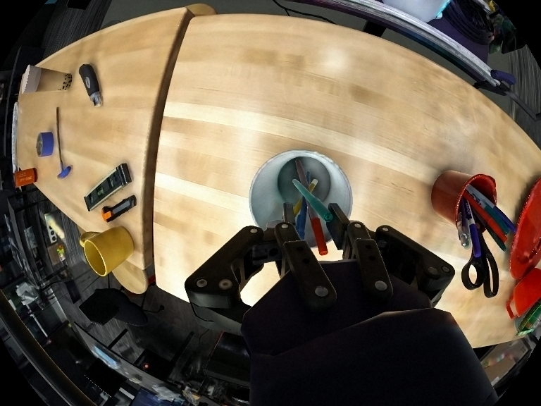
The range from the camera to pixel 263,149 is 11.8 in.
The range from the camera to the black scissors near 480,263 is 6.1 in.
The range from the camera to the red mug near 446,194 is 8.6 in.
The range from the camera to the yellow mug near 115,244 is 13.8 in.
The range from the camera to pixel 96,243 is 12.1 in.
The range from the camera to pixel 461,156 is 9.3 in.
